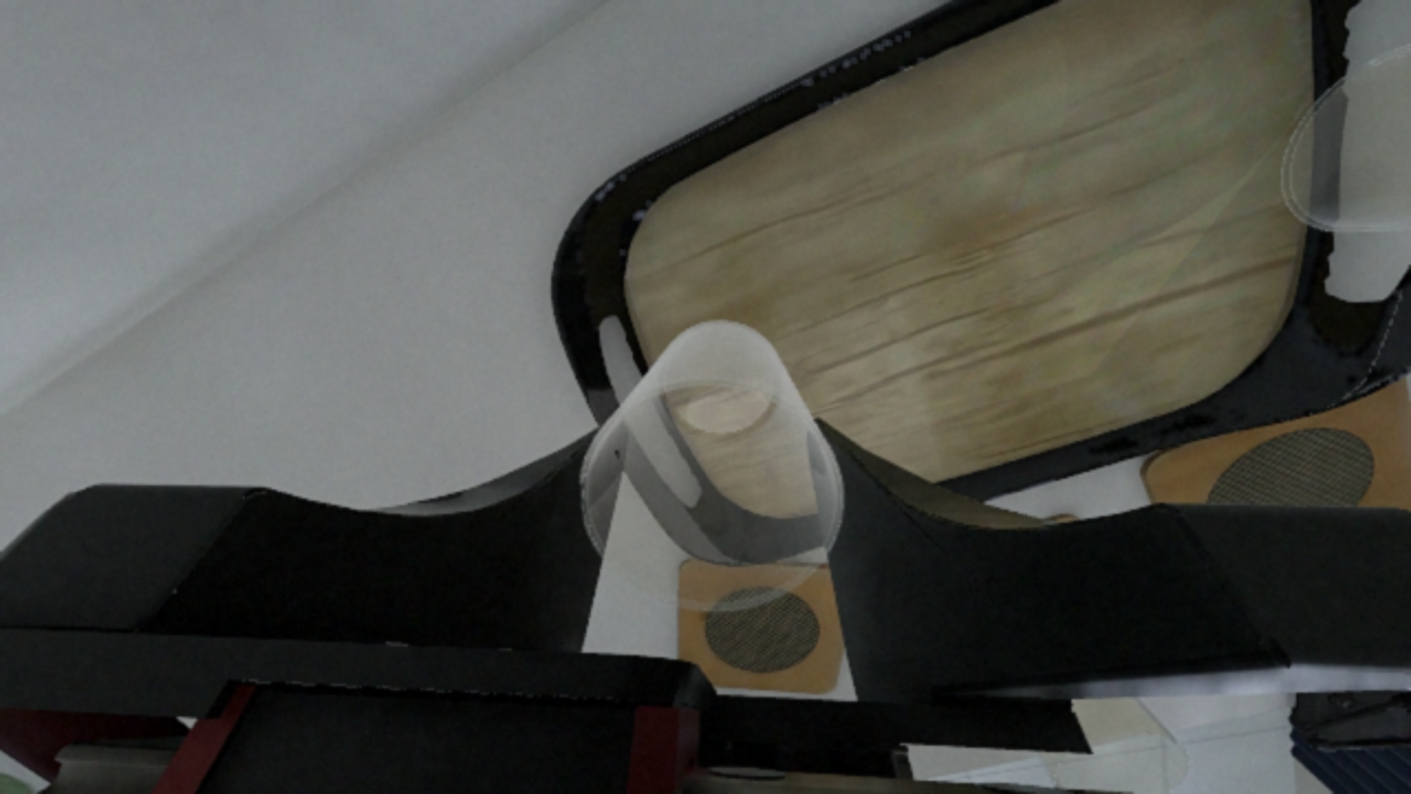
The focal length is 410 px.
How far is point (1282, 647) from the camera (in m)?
0.03
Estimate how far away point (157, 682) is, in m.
0.03
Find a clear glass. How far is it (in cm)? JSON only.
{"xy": [728, 413], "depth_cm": 22.1}
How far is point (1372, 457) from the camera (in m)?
0.28
